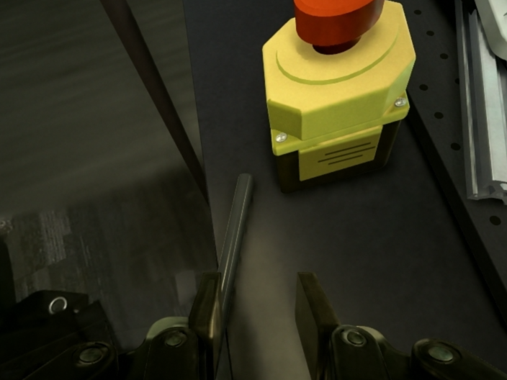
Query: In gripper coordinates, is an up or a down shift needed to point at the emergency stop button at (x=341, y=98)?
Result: up
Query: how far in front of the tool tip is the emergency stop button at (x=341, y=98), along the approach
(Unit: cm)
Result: approximately 4.4cm
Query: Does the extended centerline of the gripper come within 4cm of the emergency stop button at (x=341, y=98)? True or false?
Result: false
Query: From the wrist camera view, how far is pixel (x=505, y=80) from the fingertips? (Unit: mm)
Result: approximately 201mm
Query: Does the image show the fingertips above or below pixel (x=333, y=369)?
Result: above
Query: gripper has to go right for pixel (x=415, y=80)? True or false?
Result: true
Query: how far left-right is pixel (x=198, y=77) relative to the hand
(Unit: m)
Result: left 0.049m
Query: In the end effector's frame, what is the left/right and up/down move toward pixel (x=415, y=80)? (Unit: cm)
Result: right 11.5cm; up 9.8cm
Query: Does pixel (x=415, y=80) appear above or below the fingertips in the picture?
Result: above
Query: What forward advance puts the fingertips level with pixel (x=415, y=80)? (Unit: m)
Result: approximately 0.120m
